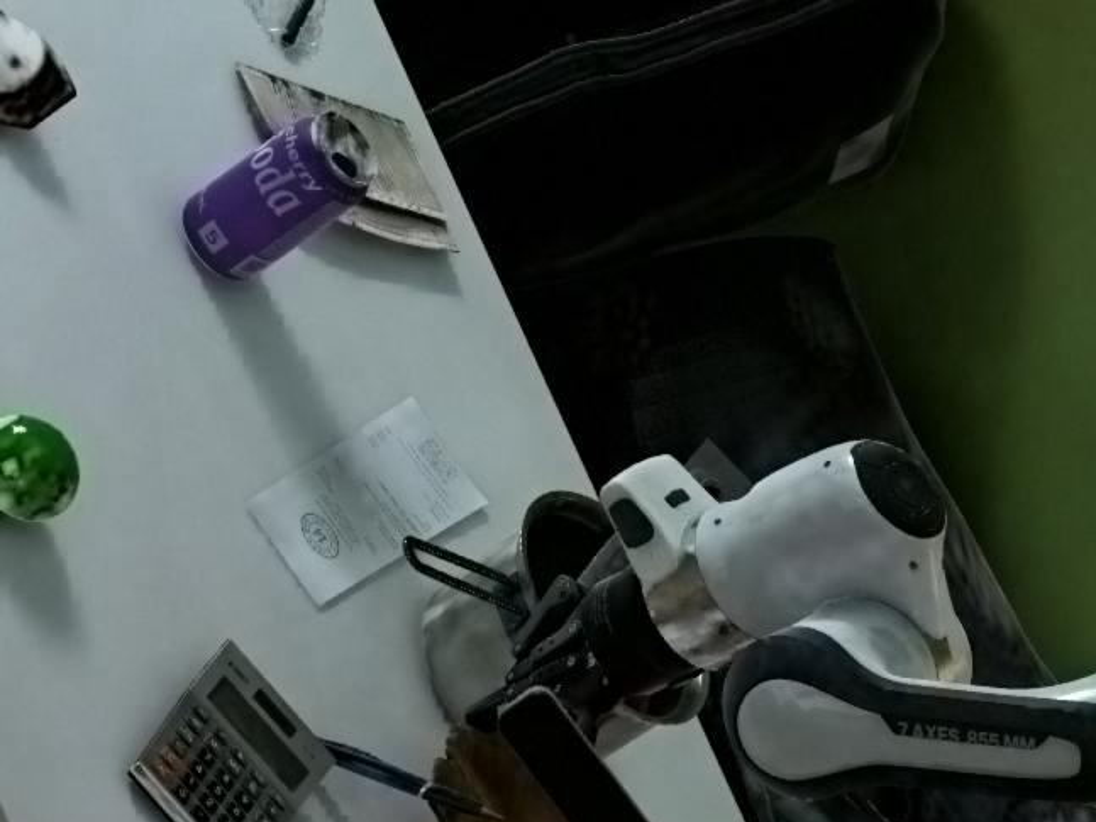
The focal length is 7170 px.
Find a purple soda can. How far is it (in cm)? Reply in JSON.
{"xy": [309, 149], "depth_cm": 456.3}
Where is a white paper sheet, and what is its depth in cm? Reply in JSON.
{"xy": [343, 522], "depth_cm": 459.9}
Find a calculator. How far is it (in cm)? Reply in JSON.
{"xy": [231, 714], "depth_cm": 436.3}
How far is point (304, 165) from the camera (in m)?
4.563
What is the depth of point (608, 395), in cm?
525.0
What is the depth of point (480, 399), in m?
4.808
